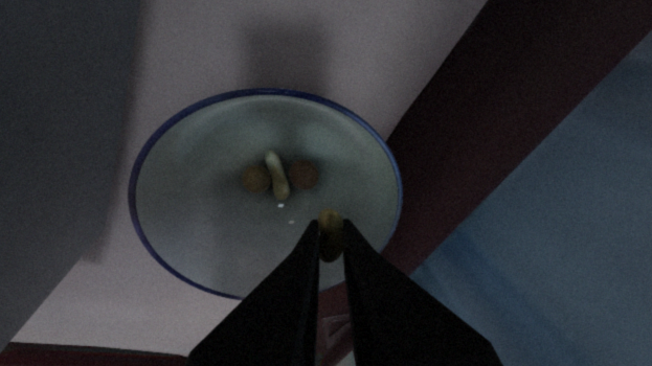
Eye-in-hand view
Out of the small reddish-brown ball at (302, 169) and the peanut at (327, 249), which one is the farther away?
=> The small reddish-brown ball.
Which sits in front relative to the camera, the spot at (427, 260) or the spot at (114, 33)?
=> The spot at (114, 33).
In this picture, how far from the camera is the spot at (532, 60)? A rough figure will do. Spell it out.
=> Eighteen centimetres.
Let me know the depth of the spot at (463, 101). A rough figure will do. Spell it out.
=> Nineteen centimetres.
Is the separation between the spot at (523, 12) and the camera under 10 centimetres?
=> Nope.
